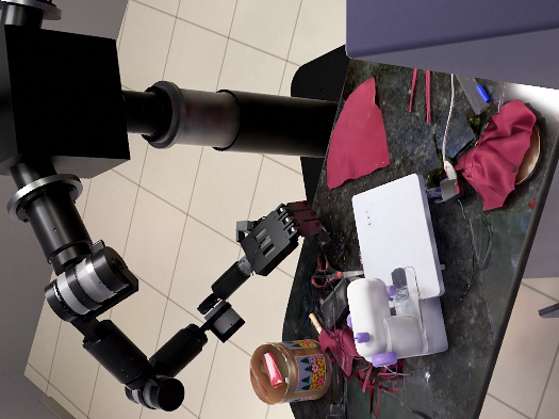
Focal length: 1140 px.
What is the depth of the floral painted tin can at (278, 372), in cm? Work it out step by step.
Physical span ≈ 20.0 cm
Opposite edges: (249, 375), (332, 368)
Span in pixels = sqrt((332 - 249)^2 + (375 - 368)^2) = 83 px
Distance from the camera = focal length * physical span / span in pixels = 1140 * 20.0 / 83 = 274.7 cm
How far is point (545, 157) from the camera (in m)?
2.299
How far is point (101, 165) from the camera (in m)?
2.580
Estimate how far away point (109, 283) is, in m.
2.354
